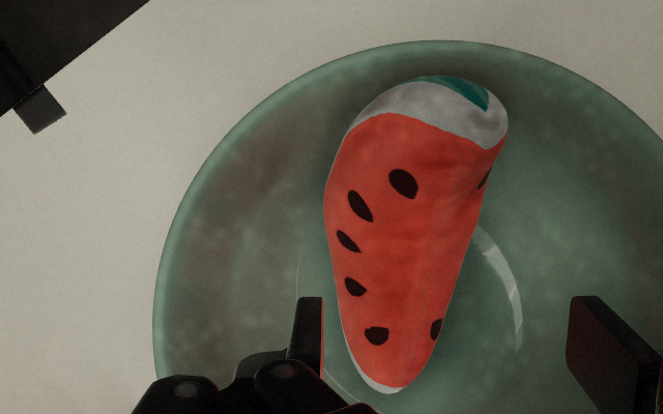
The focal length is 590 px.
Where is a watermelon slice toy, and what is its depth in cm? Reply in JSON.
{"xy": [420, 180], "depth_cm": 16.2}
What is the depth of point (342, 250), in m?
0.204
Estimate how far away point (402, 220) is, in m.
0.176
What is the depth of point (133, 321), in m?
0.263
